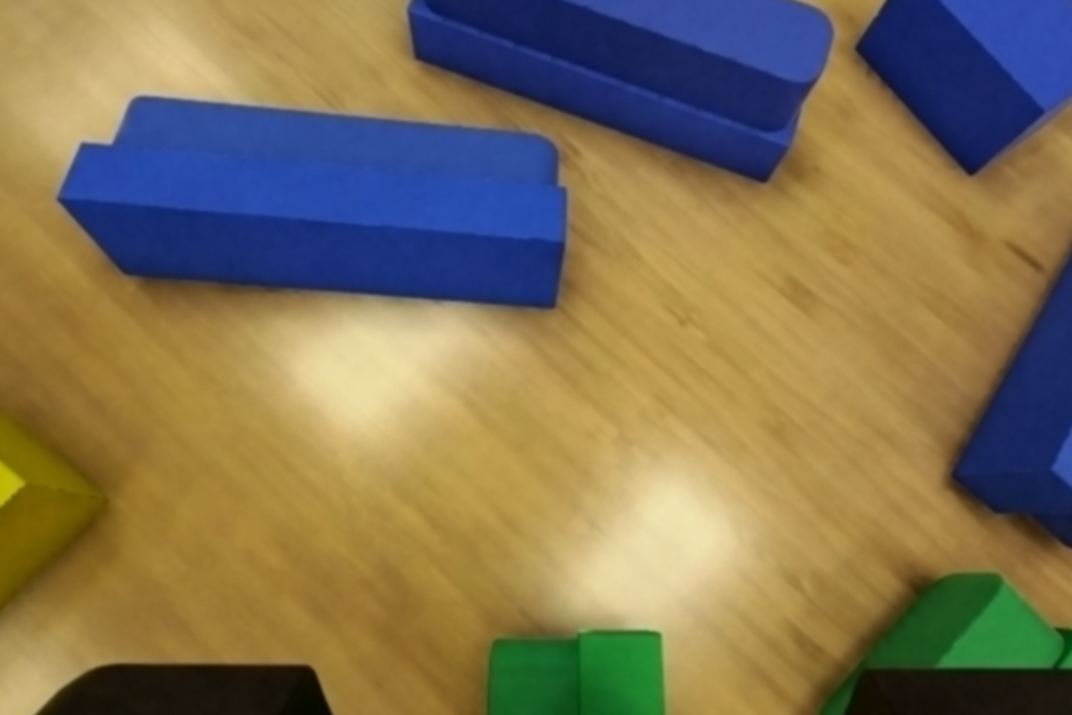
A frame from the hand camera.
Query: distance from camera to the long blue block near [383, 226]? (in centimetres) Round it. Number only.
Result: 16
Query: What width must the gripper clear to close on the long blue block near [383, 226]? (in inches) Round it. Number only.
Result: 2
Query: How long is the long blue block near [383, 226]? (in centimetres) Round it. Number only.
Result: 13
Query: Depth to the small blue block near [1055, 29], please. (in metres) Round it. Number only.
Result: 0.19
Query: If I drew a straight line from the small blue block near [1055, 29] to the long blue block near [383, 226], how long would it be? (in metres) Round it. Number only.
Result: 0.22
